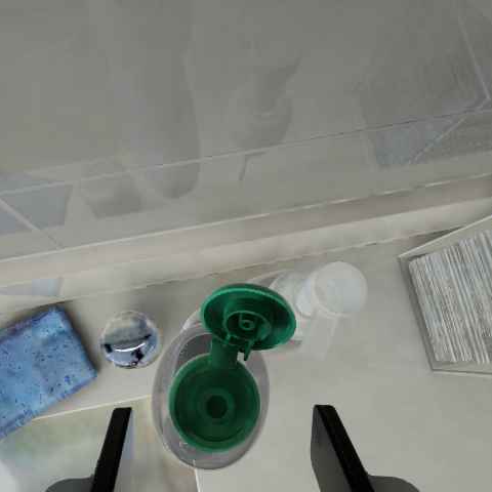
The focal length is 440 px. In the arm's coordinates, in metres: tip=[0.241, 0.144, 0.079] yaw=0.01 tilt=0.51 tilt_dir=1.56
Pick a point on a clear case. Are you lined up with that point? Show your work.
Clear case: at (462, 302)
Spot straight below the gripper: (220, 417)
Error right in the picture ≈ 0.180 m
Error up in the picture ≈ 0.055 m
Picture right, in the arm's axes = (cos(yaw), sin(yaw)) = (cos(0.01), sin(0.01)) = (1.000, 0.010)
Picture up, in the arm's axes = (-sin(yaw), cos(yaw)) = (-0.010, 1.000)
Move = error right × picture right + error up × picture up = 0.180 × (1.000, 0.010) + 0.055 × (-0.010, 1.000) = (0.179, 0.057) m
New position = tip + move = (0.241, 0.144) + (0.179, 0.057) = (0.420, 0.201) m
Length of the move = √(0.179² + 0.057²) = 0.188 m
Lined up (within 0.02 m)? 0.188 ≥ 0.02, so no
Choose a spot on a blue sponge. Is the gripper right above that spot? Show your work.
Blue sponge: at (8, 397)
Spot straight below the gripper: (220, 417)
Error right in the picture ≈ -0.152 m
Error up in the picture ≈ -0.011 m (measured parallel to the ground, though from here the point appears above the landing spot)
Picture right, in the arm's axes = (cos(yaw), sin(yaw)) = (cos(0.01), sin(0.01)) = (1.000, 0.010)
Picture up, in the arm's axes = (-sin(yaw), cos(yaw)) = (-0.010, 1.000)
Move = error right × picture right + error up × picture up = -0.152 × (1.000, 0.010) + (-0.011) × (-0.010, 1.000) = (-0.152, -0.013) m
New position = tip + move = (0.241, 0.144) + (-0.152, -0.013) = (0.089, 0.131) m
Length of the move = √((-0.152)² + (-0.013)²) = 0.153 m
Lined up (within 0.02 m)? 0.153 ≥ 0.02, so no
